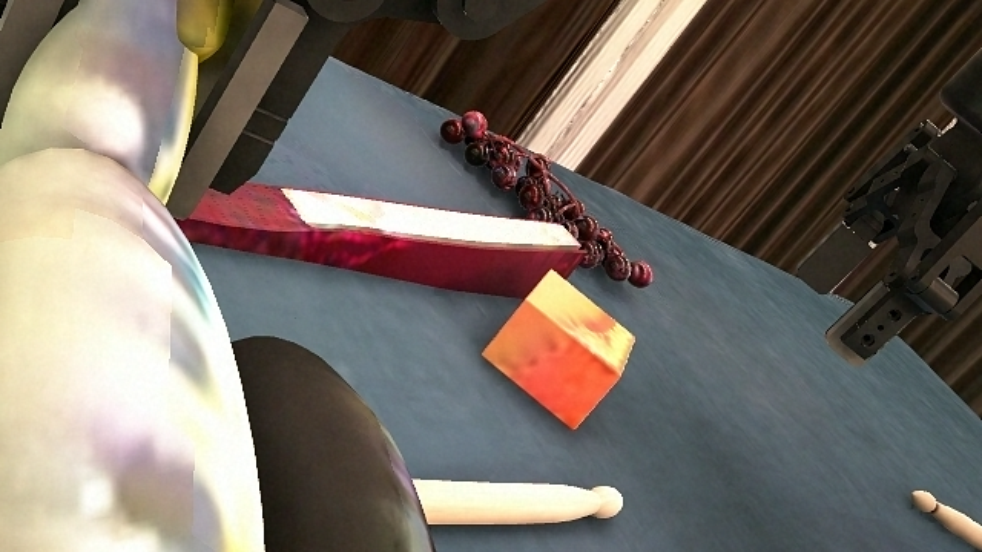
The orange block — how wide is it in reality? 0.056 m.
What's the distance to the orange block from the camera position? 0.466 m.
